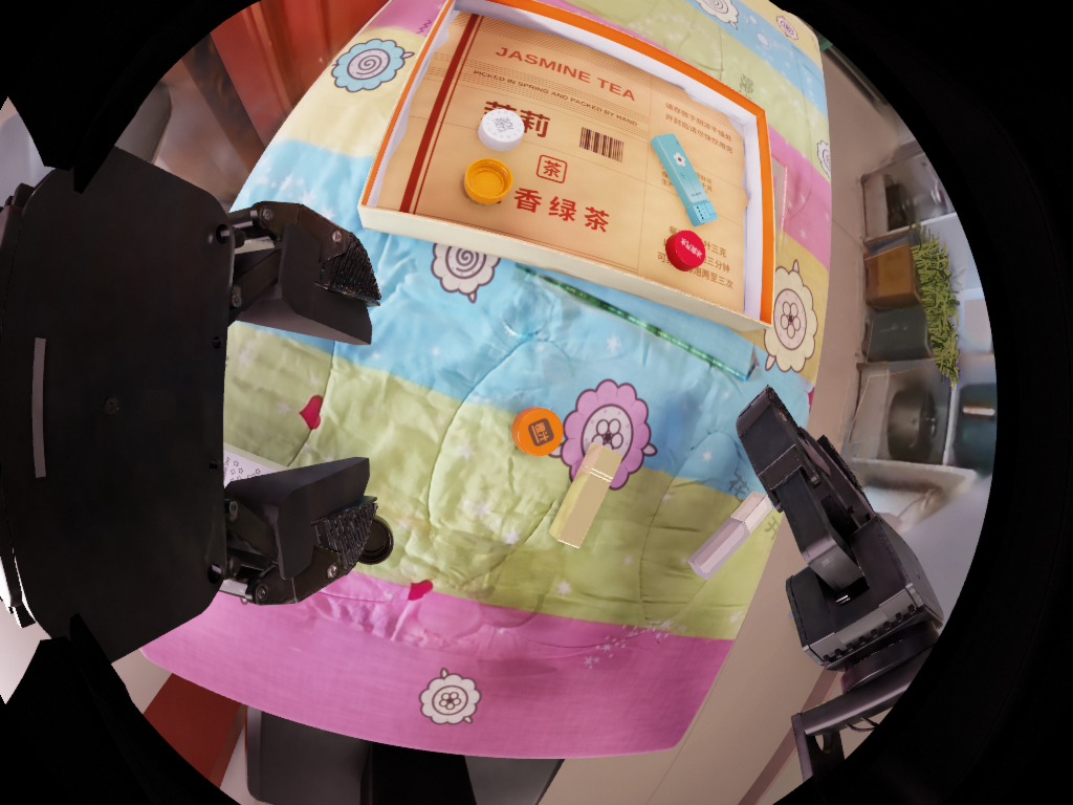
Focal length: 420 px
Depth of the red bottle cap at 691,252 from the viewer? -> Looks like 285 mm.
The orange bottle cap at 534,422 width? -> I'd say 32 mm.
How far is the white bottle cap at 496,126 from where the picture was taken? -> Depth: 241 mm.
